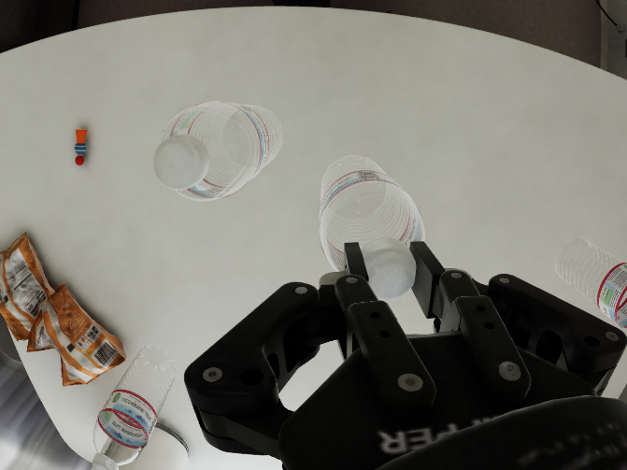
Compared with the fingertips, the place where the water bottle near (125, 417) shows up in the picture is lower.
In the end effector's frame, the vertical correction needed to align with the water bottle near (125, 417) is 209 millimetres down.
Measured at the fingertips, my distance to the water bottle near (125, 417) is 328 millimetres.
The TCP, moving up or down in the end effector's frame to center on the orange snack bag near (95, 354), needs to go 213 millimetres down.
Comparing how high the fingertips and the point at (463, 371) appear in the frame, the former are higher.
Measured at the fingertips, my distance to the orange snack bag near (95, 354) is 435 millimetres.
